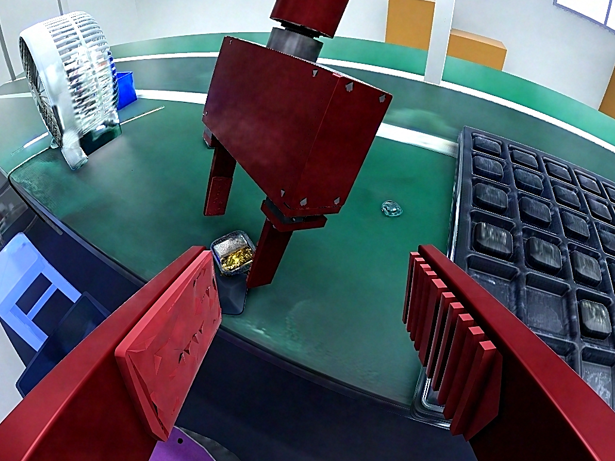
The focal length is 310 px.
lens-to-white desk fan at (x=44, y=62) distance: 11.2 inches
lens-to-point (x=316, y=324) distance: 9.5 inches
lens-to-dark grey rounded block at (x=540, y=250) distance: 9.7 inches
lens-to-point (x=247, y=72) distance: 7.8 inches
lens-to-point (x=395, y=141) distance: 17.2 inches
